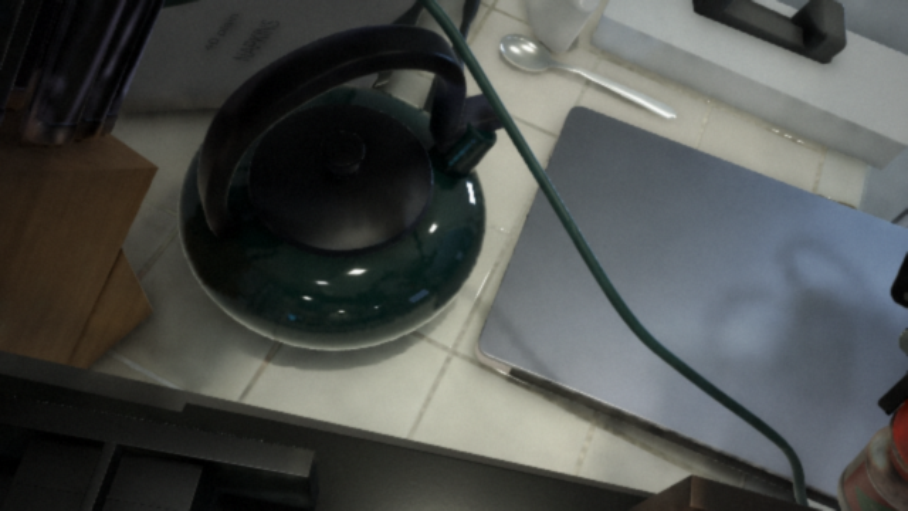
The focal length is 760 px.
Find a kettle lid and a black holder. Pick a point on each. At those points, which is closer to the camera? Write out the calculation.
Kettle lid: pixel (358, 198), depth ≈ 47.6 cm
Black holder: pixel (825, 17), depth ≈ 66.8 cm
Compare the depths: 47.6 < 66.8
Answer: kettle lid
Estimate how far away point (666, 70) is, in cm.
69.8
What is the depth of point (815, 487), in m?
0.514
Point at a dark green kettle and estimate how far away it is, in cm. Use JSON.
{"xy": [441, 247], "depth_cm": 49.2}
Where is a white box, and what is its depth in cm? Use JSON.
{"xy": [691, 50], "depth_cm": 67.2}
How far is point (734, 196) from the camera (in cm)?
62.5
